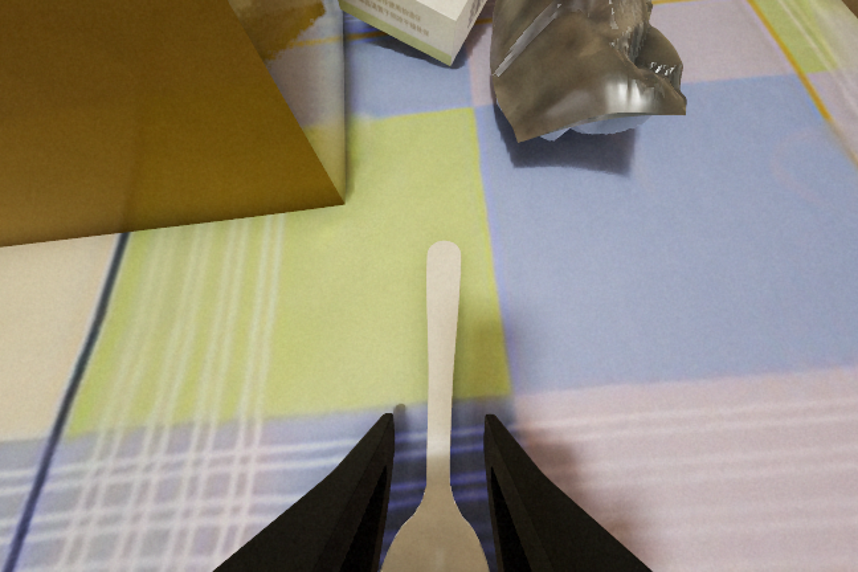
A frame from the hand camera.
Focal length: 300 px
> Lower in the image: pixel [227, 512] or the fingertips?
Pixel [227, 512] is lower in the image.
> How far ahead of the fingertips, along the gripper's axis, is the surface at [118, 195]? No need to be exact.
Still 5 centimeters.
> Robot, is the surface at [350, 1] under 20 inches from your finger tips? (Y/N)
Y
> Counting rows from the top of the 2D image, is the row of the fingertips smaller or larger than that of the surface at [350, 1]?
The row number is larger for the fingertips.
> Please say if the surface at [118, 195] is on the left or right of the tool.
I'd say left.
